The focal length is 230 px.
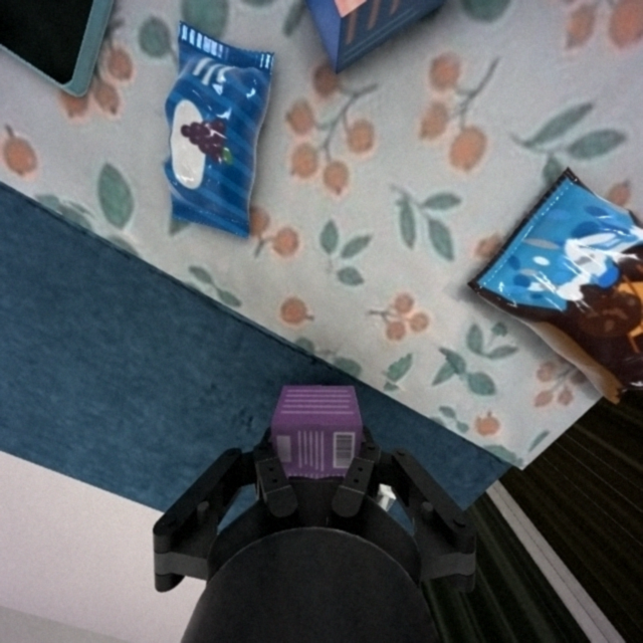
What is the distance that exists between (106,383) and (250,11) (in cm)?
33.0

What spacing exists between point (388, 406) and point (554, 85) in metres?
0.29

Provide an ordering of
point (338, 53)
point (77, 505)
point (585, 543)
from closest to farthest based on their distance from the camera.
point (338, 53)
point (585, 543)
point (77, 505)

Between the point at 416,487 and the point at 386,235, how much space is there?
6.90 inches

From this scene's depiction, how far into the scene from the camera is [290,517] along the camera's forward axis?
0.303 feet

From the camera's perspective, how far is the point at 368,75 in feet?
0.53

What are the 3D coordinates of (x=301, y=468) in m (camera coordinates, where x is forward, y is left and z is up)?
(0.160, 0.014, -0.104)

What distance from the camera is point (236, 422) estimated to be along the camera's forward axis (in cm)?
24.6

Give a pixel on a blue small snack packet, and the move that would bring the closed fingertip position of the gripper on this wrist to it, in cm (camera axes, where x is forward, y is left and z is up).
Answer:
(222,177), offset (-4.0, 6.3, 19.0)

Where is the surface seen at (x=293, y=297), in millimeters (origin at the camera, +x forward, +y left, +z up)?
(206, 25, 21)

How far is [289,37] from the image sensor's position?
15.5 cm

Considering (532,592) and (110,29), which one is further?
(532,592)

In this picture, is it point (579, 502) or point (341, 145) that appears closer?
point (341, 145)

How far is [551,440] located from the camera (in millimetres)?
255

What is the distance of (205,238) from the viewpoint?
19.1cm

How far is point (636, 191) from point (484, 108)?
14.8 cm

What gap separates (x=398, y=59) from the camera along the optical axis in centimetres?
16.0

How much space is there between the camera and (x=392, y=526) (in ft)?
0.31
